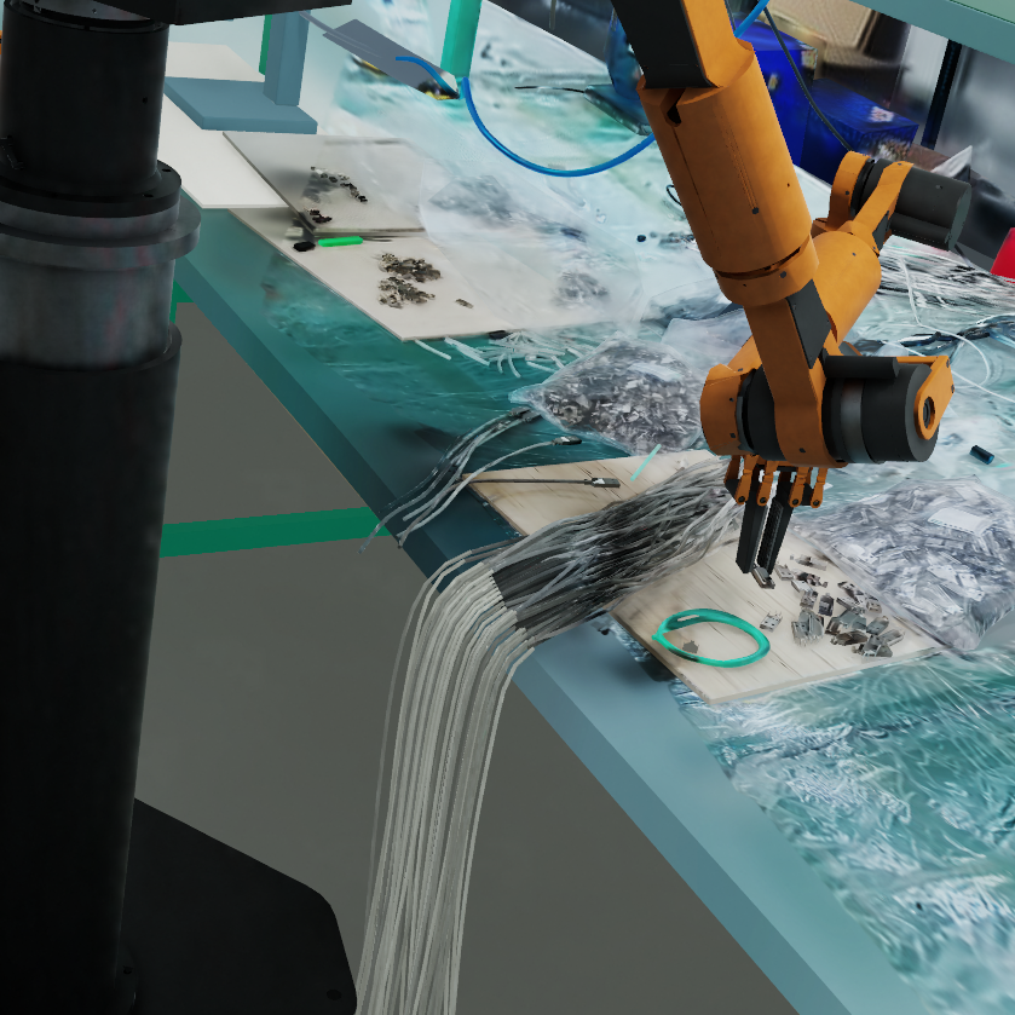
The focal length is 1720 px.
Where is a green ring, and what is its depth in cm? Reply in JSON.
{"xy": [721, 616], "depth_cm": 145.7}
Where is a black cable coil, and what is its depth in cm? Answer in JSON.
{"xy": [985, 328], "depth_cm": 236.0}
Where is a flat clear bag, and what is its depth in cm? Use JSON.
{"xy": [557, 293], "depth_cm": 209.2}
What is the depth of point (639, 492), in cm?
167.2
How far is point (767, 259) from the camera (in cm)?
95.5
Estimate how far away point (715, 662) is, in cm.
139.2
